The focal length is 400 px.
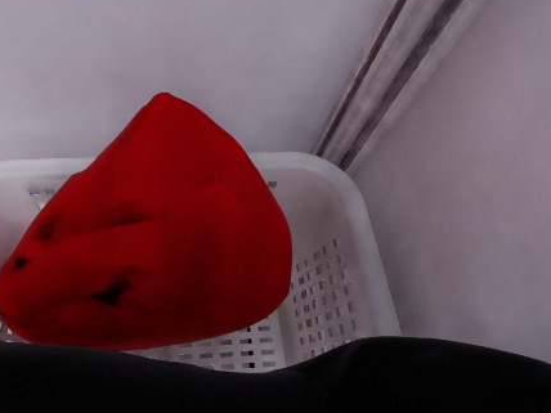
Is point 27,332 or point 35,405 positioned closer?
point 35,405

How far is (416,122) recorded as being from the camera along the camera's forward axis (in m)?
0.248

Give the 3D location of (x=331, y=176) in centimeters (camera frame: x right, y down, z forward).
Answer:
(3.2, -1.9, 27.1)

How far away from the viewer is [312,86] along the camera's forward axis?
0.273 metres

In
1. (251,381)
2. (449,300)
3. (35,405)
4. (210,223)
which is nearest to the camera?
(35,405)

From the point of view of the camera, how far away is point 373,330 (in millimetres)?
234

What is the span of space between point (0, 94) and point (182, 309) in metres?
0.193

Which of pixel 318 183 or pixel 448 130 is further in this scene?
pixel 318 183

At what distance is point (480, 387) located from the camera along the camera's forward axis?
0.096 meters

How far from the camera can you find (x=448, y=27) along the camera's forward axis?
0.205 meters

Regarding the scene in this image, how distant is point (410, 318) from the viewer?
250mm

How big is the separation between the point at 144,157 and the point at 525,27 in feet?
0.557

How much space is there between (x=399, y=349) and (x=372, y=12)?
0.181m

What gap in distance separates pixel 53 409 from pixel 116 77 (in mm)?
212

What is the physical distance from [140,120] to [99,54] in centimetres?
5.8

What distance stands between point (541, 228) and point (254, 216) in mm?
111

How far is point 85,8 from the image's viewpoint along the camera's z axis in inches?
7.69

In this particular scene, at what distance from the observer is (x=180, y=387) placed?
0.115 m

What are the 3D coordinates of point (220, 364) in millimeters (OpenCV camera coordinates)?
(-45, 121, 298)

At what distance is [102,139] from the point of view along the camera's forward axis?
0.967 feet

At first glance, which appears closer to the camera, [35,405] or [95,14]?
[35,405]

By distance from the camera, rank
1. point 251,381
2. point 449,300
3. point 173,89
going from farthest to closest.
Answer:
1. point 173,89
2. point 449,300
3. point 251,381

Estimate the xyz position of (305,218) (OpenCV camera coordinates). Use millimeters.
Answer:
(18, 9, 298)
